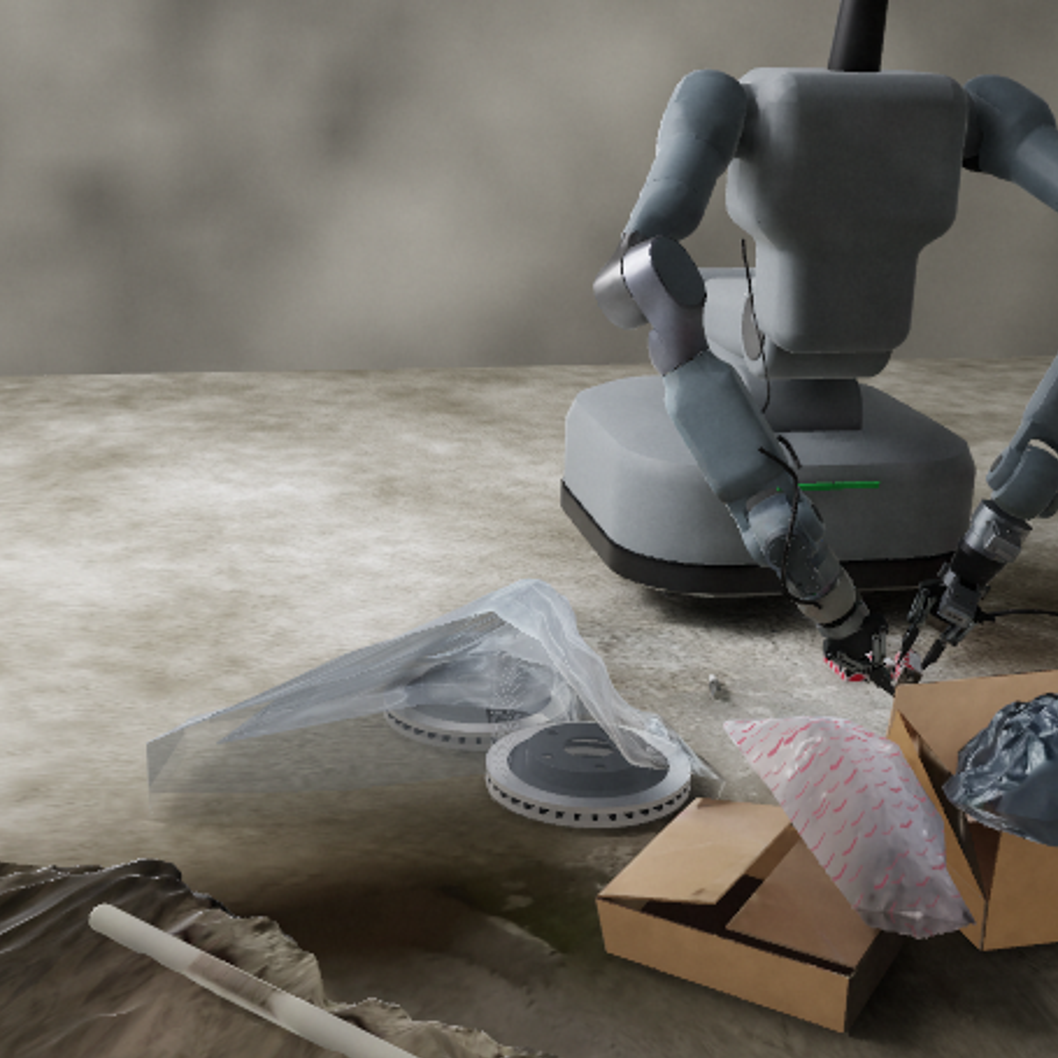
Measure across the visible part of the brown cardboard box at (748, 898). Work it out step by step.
Actual size ≈ 28.0 cm
Endpoints: (632, 859), (899, 950)
Size in pixels = sqrt((899 - 632)^2 + (950 - 859)^2) = 282 px
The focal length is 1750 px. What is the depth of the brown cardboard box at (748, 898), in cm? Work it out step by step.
Depth = focal length * actual size / size in pixels = 1750 * 28.0 / 282 = 173.8 cm
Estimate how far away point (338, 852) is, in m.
1.939
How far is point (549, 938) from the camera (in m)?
1.775
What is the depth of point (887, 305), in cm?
248.0
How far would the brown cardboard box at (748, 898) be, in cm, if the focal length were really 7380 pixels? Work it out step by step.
Depth = focal length * actual size / size in pixels = 7380 * 28.0 / 282 = 732.8 cm
